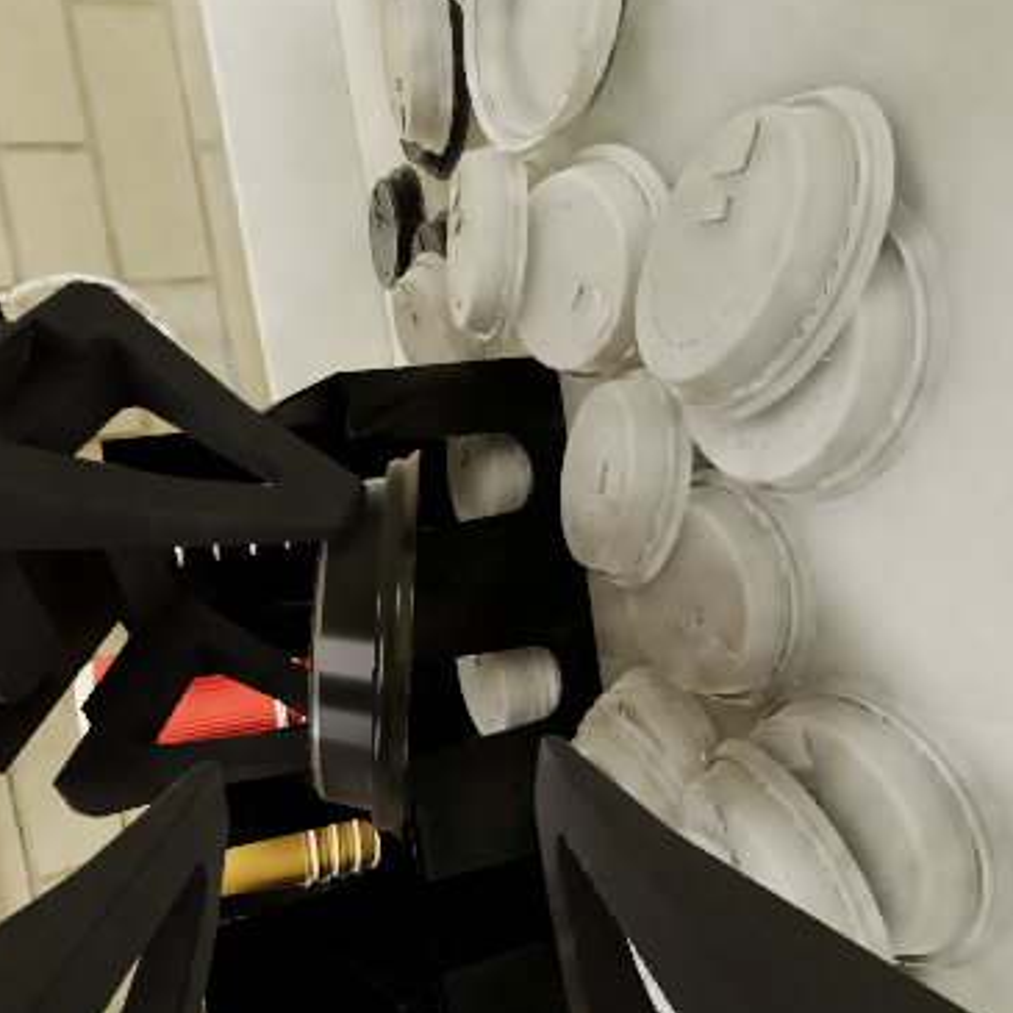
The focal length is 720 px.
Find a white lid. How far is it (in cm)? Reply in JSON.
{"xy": [731, 548], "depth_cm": 22.4}
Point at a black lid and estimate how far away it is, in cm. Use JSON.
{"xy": [342, 650], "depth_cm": 12.6}
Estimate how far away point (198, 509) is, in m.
0.13
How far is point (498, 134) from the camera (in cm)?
28.2
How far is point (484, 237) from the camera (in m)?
0.28
